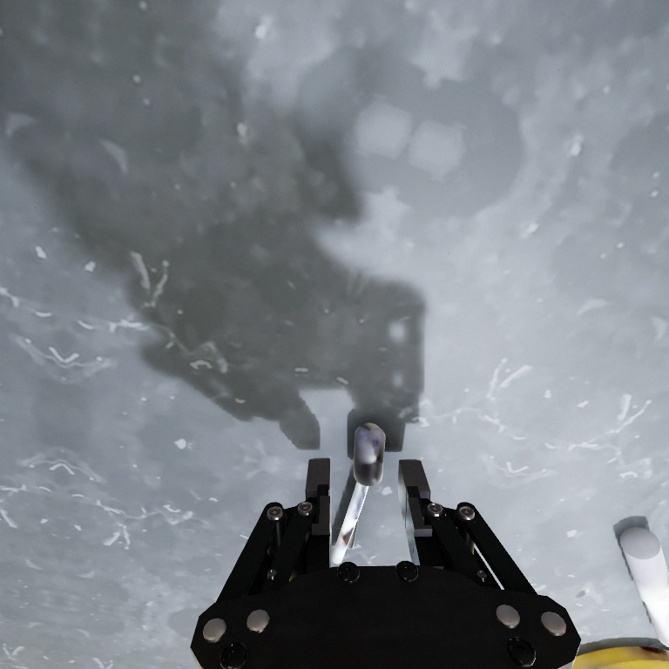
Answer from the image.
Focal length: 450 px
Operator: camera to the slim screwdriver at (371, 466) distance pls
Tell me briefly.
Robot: Estimated at 0.174 meters.
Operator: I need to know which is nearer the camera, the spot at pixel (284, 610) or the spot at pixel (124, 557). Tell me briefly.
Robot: The spot at pixel (284, 610) is nearer.
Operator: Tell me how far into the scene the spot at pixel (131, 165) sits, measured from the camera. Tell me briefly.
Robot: Close to 0.131 meters.
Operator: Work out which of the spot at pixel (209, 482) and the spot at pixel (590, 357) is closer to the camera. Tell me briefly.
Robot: The spot at pixel (590, 357) is nearer.
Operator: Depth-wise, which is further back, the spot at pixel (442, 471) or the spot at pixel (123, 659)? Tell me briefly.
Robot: The spot at pixel (123, 659) is farther.
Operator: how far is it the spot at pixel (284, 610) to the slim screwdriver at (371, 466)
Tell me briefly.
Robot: About 0.070 meters, straight-line.
